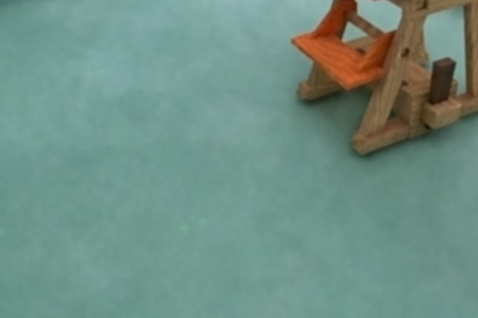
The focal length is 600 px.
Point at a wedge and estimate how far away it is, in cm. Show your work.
Position in the image: (438, 78)
Edges: (439, 103), (445, 58)
Size in pixels = sqrt((445 - 439)^2 + (103 - 58)^2) = 45 px
Physical size ≈ 3.3 cm
Distance from the camera = focal length * physical size / size in pixels = 600 * 3.3 / 45 = 44.0 cm
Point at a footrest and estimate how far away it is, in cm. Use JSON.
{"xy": [322, 53], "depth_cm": 42.4}
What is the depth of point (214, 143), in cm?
43.7
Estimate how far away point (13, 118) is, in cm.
46.2
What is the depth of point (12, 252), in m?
0.35
